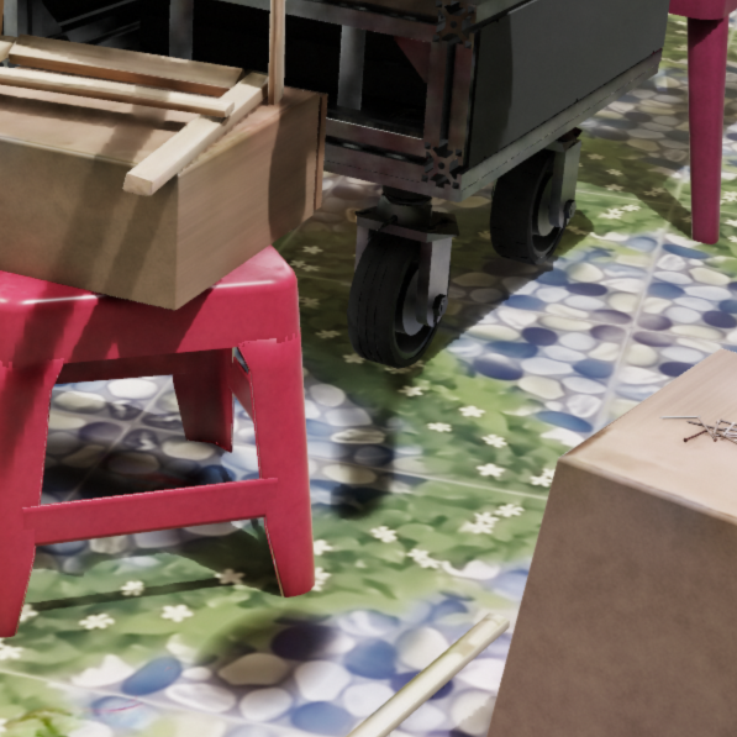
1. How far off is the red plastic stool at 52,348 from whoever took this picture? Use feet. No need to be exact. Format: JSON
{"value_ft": 5}
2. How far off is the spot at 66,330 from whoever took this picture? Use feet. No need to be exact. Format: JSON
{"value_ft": 5}
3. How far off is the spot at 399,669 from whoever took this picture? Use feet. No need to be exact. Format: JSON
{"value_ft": 5}
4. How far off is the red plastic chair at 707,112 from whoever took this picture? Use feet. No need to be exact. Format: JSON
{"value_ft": 7}
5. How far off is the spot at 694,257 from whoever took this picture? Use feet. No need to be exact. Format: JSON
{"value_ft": 7}
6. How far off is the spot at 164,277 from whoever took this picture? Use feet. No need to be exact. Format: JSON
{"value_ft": 4}
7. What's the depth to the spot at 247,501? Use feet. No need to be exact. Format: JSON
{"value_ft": 5}
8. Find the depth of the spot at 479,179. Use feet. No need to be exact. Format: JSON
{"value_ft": 6}
